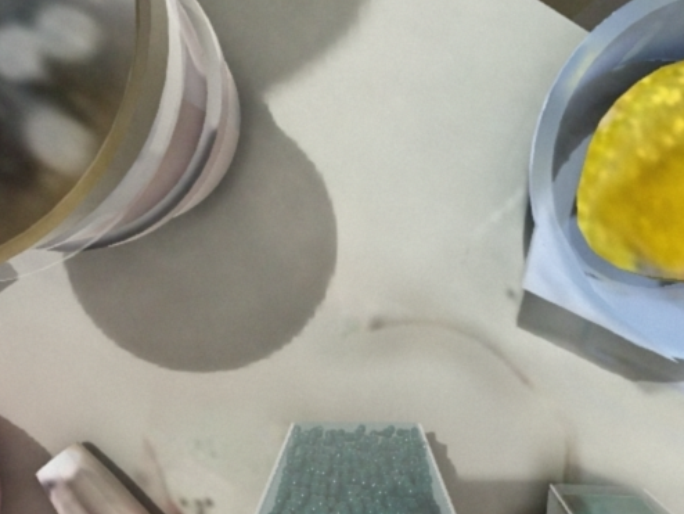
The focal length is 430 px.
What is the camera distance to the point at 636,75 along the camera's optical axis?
15.4cm

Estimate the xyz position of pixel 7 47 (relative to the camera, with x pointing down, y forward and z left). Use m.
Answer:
(-0.042, 0.085, 0.067)

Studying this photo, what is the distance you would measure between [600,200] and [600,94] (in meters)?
0.045

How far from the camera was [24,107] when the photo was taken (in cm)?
8.7

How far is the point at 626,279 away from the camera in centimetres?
16.5

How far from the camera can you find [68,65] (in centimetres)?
8.6

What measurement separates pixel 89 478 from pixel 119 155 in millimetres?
148

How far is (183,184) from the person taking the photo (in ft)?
0.431

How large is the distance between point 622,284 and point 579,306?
0.049m

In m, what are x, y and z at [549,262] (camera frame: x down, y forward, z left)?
(0.001, 0.130, -0.064)

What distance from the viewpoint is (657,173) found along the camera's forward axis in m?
0.144

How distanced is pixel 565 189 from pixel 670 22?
6.3cm

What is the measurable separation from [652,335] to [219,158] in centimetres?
15.4

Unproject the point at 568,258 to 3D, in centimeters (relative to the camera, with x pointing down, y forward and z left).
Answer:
(0.0, 12.9, -7.0)

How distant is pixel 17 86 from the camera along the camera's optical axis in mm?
86

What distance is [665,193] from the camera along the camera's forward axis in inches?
5.69

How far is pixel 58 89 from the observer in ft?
0.284

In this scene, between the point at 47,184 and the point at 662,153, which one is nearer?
the point at 47,184

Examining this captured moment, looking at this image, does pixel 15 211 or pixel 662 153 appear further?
pixel 662 153

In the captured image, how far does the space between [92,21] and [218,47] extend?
0.160 ft
